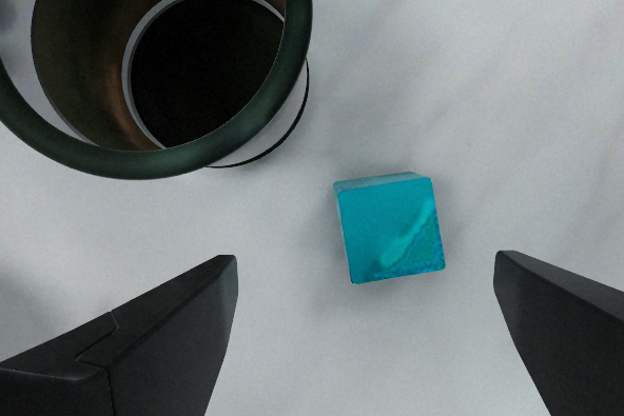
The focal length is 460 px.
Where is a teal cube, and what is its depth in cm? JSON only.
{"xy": [377, 222], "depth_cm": 17.9}
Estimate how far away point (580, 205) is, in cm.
22.5
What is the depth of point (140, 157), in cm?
11.6
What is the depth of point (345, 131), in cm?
22.0
